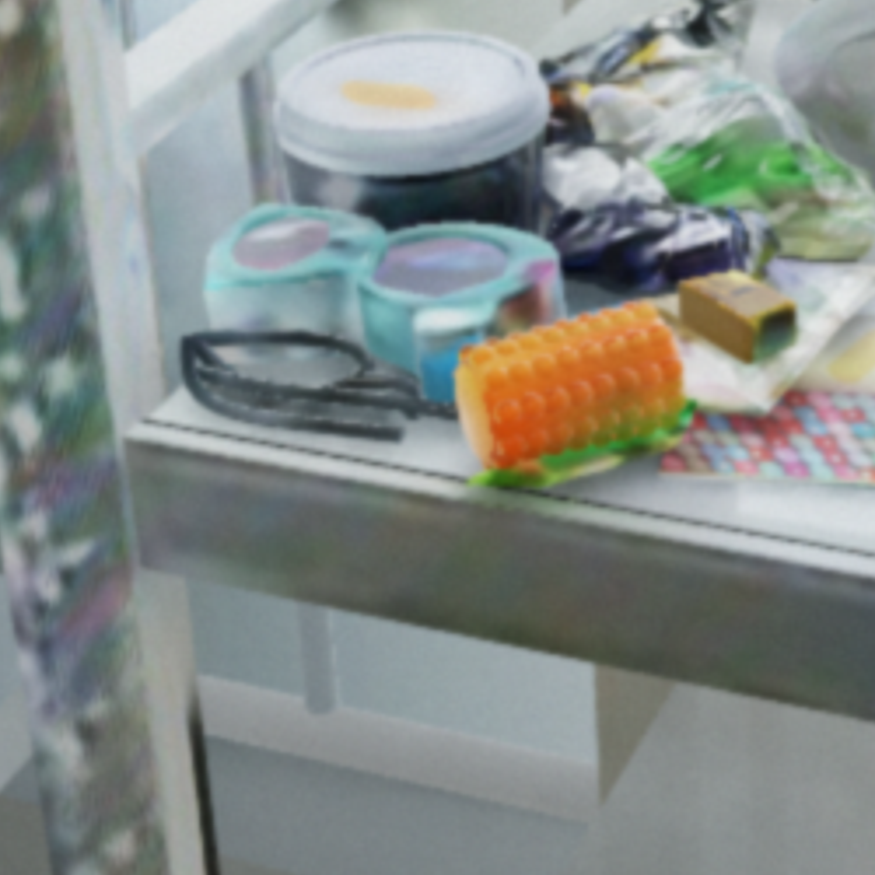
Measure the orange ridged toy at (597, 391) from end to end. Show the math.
Real size ≈ 6.7 cm
Edge pixels: (462, 427), (682, 369)
Apparent size = √((682 − 462)² + (427 − 369)²) = 228 px
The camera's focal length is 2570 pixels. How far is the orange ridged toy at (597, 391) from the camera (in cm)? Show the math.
Depth = focal length × real size ÷ apparent size = 2570 × 6.7 ÷ 228 = 75.5 cm
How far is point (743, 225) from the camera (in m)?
0.86
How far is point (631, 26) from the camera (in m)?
1.03
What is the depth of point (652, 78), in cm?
98.7
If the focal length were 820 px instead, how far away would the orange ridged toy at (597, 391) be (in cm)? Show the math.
Depth = focal length × real size ÷ apparent size = 820 × 6.7 ÷ 228 = 24.1 cm
